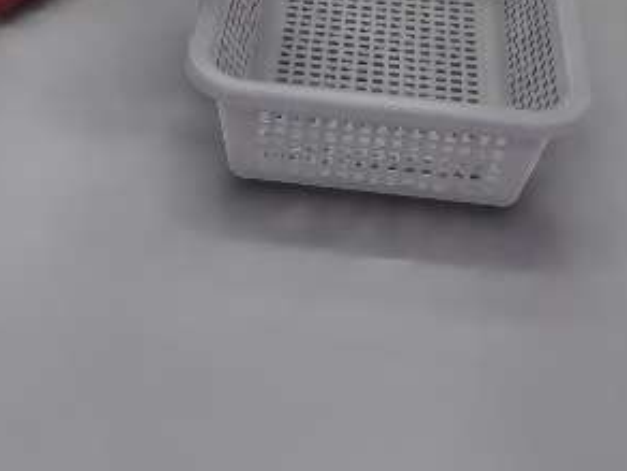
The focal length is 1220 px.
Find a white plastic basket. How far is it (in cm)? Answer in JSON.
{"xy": [546, 44], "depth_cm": 88.5}
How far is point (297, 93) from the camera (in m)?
0.78
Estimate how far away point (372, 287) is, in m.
0.81
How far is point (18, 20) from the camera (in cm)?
100.7
